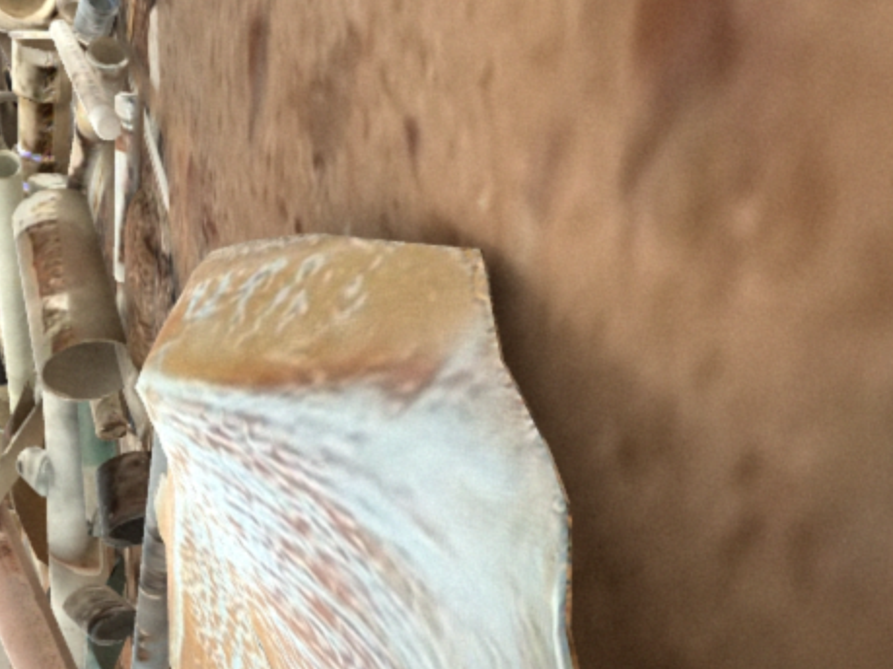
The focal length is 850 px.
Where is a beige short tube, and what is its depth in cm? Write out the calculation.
Position in the image: (86, 364)
Edge pixels: (53, 189), (89, 400)
Apparent size = √((89 − 53)² + (400 − 189)²) = 214 px
Real size ≈ 13.3 cm
Distance = focal length × real size ÷ apparent size = 850 × 13.3 ÷ 214 = 52.8 cm
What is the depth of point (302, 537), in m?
0.165
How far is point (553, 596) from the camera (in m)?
0.089
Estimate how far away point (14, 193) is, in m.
0.536
